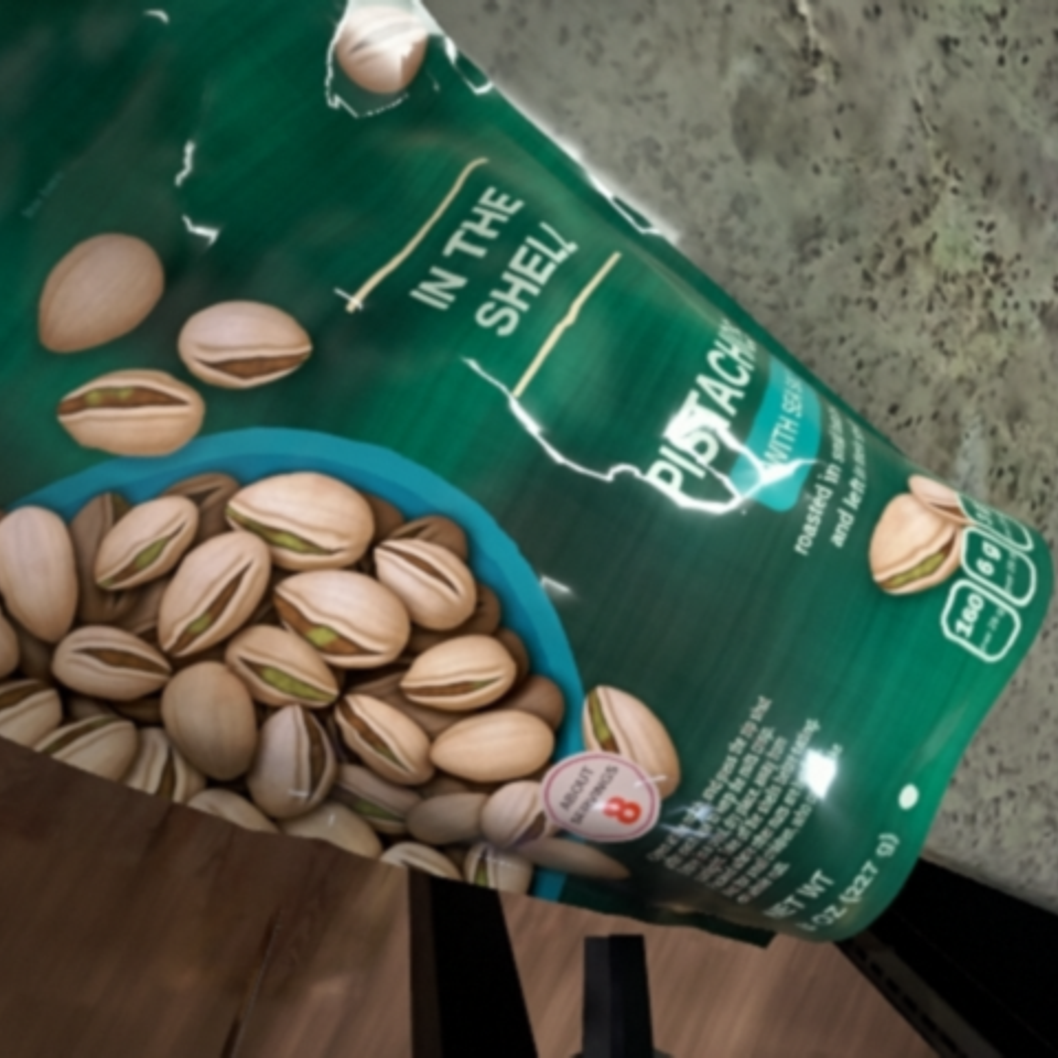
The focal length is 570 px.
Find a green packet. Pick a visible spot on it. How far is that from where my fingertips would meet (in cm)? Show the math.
Where the fingertips would meet: pixel (615, 974), depth ≈ 12.3 cm
Green packet: pixel (318, 426), depth ≈ 8.6 cm
Forward = object depth - fingertip depth = 8.6 - 12.3 = -3.7 cm
Right of the fingertips ≈ -4.5 cm
Down from the fingertips ≈ -11.1 cm
Straight-line distance = √(forward² + right² + down²) = √((-3.7)² + (-4.5)² + (-11.1)²) = 12.5 cm
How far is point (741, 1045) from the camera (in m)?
1.236
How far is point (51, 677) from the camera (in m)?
0.081
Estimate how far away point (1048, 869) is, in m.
0.189
